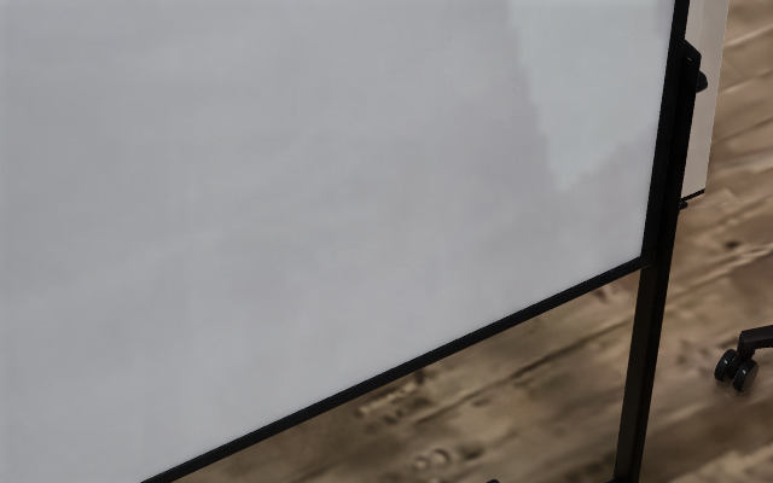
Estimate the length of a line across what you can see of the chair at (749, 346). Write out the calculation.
Actual span ~ 9.5 cm
Opposite edges: (731, 380), (760, 327)
Span in the image = sqrt((760 - 731)**2 + (380 - 327)**2) = 60 px
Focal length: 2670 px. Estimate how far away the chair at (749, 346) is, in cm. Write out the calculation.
Depth = focal length * actual span / span in the image = 2670 * 9.5 / 60 = 422.8 cm
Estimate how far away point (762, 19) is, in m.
4.799
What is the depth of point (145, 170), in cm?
260.4
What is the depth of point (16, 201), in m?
2.530
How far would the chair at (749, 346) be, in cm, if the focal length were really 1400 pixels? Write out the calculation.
Depth = focal length * actual span / span in the image = 1400 * 9.5 / 60 = 221.7 cm
